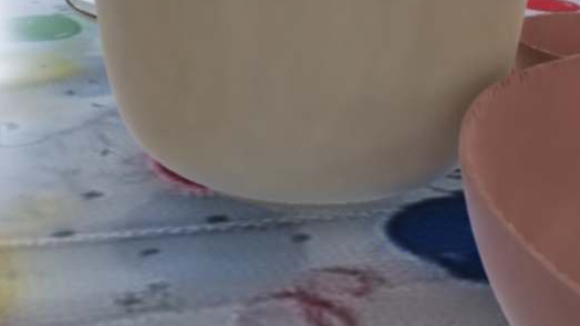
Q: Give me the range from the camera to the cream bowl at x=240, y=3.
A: ~5.8 inches
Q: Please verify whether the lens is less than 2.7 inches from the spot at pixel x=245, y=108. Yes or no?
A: no
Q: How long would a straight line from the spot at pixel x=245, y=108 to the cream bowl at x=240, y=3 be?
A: ~0.8 inches
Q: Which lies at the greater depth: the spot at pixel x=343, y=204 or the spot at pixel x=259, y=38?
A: the spot at pixel x=343, y=204
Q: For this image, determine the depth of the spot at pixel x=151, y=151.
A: ~7.1 inches
